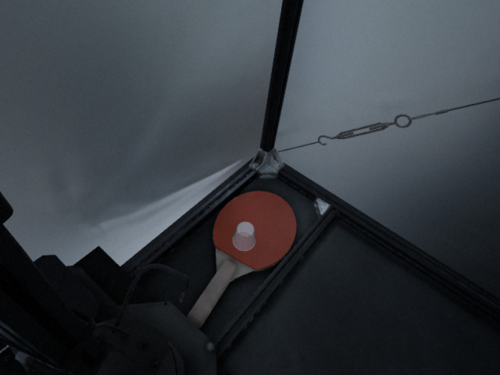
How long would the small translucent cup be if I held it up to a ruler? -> Approximately 2 inches.
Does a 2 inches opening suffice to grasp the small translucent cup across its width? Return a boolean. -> true
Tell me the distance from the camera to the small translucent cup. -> About 19 inches.
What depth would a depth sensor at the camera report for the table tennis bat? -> It's roughly 22 inches from the lens.
